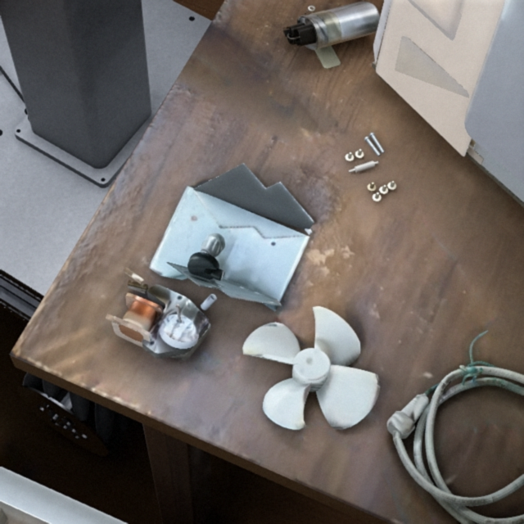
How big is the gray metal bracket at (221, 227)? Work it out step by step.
Physical size ≈ 13.1 cm
Edge pixels: (176, 208), (299, 260)
Size in pixels = √((299 - 176)² + (260 - 208)²) = 134 px
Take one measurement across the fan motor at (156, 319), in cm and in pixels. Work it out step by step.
Physical size ≈ 5.9 cm
Edge pixels: (143, 348), (171, 290)
Size in pixels = √((171 - 143)² + (348 - 290)²) = 64 px
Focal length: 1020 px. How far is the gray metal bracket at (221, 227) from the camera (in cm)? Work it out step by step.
Distance = focal length · physical size / size in pixels = 1020 · 13.1 / 134 = 99.7 cm
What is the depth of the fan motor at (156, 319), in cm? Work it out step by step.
Distance = focal length · physical size / size in pixels = 1020 · 5.9 / 64 = 94.0 cm
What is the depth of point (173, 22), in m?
1.676
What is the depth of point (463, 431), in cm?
89.3
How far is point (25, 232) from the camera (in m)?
1.479
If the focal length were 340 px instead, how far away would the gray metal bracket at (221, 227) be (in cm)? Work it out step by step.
Distance = focal length · physical size / size in pixels = 340 · 13.1 / 134 = 33.2 cm
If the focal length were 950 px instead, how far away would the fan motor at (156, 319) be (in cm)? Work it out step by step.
Distance = focal length · physical size / size in pixels = 950 · 5.9 / 64 = 87.6 cm
